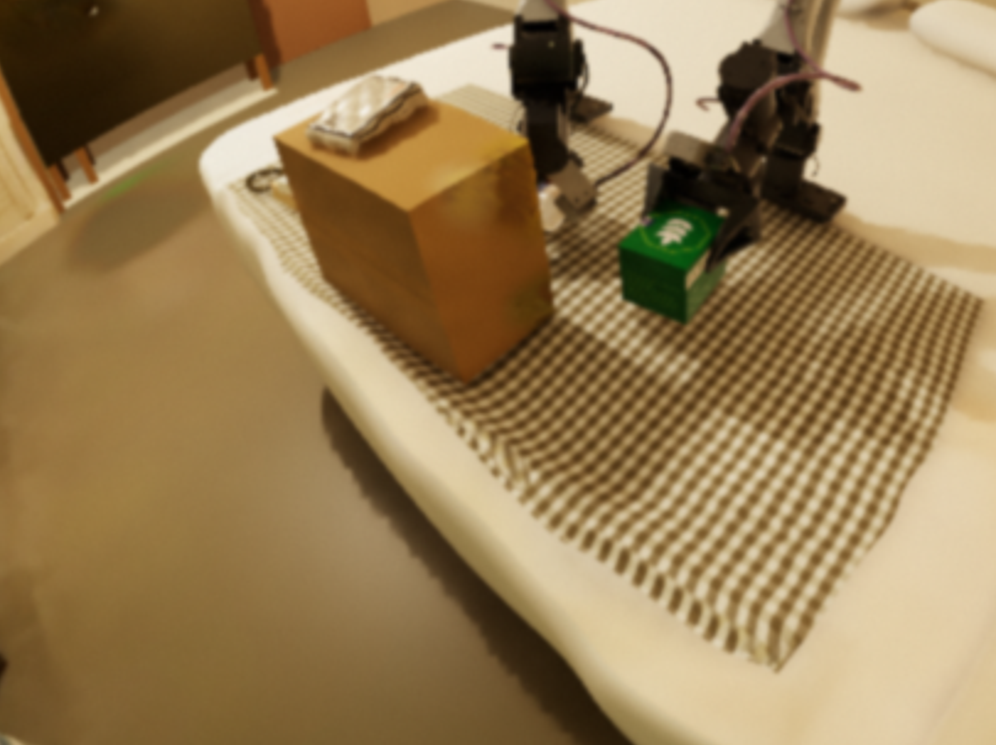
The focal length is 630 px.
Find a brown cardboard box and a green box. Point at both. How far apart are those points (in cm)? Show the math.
Brown cardboard box: at (461, 296), depth ≈ 62.7 cm
Green box: at (667, 269), depth ≈ 59.7 cm
Difference in the image plane ≈ 20.4 cm
Depth difference = 62.7 - 59.7 = 3.0 cm
Total distance = √(difference in the image plane² + depth difference²) = √(20.4² + 3.0²) = 20.6 cm
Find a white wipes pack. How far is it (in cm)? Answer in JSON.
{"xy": [362, 102], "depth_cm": 63.0}
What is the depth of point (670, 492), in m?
0.576
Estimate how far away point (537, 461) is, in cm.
60.2
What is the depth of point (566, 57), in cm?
67.5
